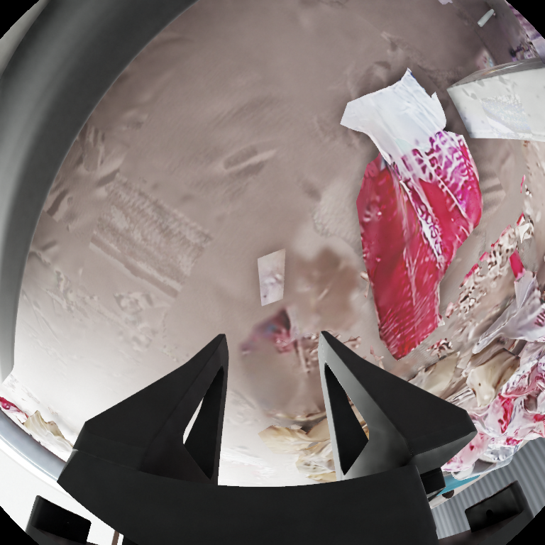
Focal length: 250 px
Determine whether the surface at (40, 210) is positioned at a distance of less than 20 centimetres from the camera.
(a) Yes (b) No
a
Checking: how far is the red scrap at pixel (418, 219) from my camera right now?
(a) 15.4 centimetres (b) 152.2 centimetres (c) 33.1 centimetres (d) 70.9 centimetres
a
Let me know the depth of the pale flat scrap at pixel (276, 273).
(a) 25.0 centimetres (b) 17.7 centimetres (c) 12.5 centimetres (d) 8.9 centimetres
b
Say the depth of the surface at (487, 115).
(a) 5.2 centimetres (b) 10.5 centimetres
b
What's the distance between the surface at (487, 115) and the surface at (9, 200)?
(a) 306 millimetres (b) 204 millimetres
a
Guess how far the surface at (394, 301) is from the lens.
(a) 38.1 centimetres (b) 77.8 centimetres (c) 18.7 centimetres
c
